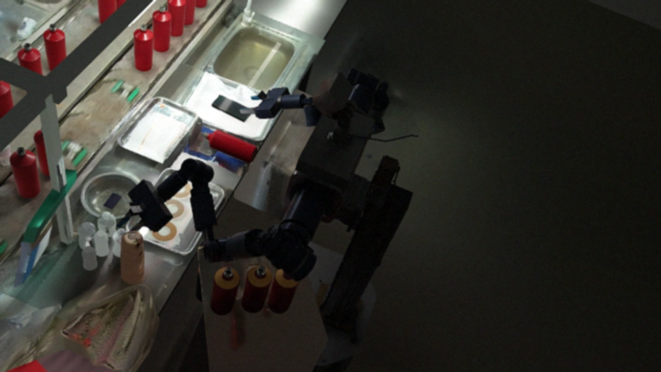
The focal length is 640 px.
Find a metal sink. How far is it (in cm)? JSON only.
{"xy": [258, 32], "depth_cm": 311.0}
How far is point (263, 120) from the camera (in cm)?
269.8
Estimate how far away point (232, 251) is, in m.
1.925
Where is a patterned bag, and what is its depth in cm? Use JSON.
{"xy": [114, 338], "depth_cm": 185.2}
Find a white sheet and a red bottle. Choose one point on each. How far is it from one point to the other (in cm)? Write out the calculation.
White sheet: pixel (149, 144), depth ~ 244.1 cm
Red bottle: pixel (220, 141), depth ~ 246.7 cm
Difference across the image ~ 26.7 cm
Depth difference = 246.7 - 244.1 = 2.6 cm
Total distance = sqrt(difference across the image**2 + depth difference**2) = sqrt(26.7**2 + 2.6**2) = 26.8 cm
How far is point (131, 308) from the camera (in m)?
1.902
